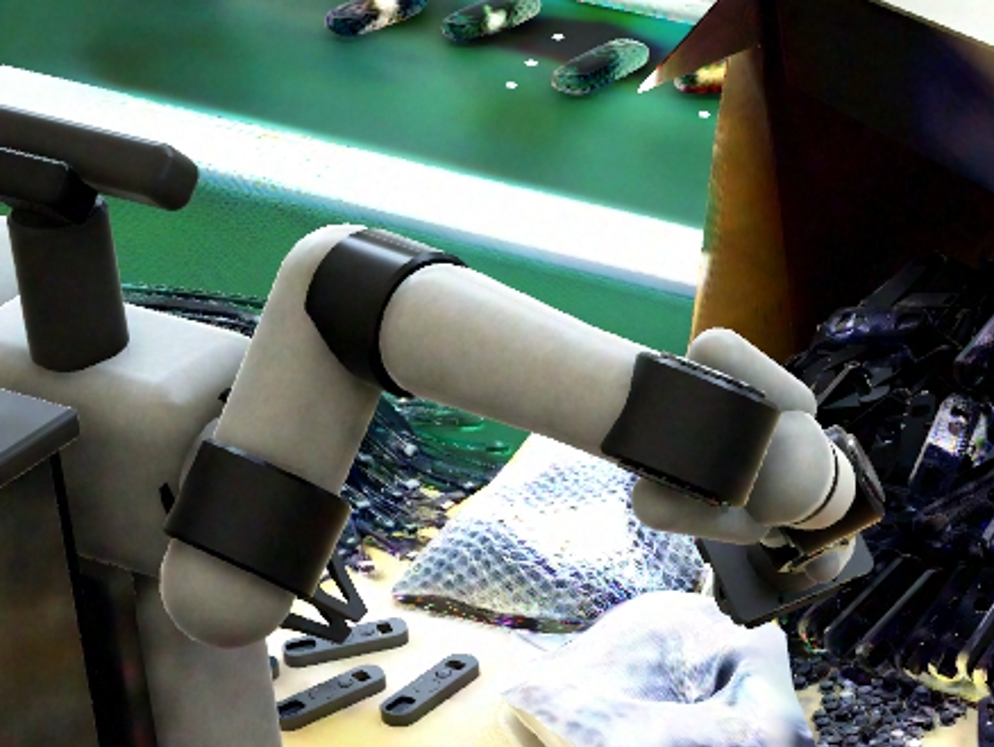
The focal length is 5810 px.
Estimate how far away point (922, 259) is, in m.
4.267
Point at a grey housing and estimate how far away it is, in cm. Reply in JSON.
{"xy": [309, 650], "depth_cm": 412.2}
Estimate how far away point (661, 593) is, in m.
4.064
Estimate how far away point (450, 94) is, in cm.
502.2
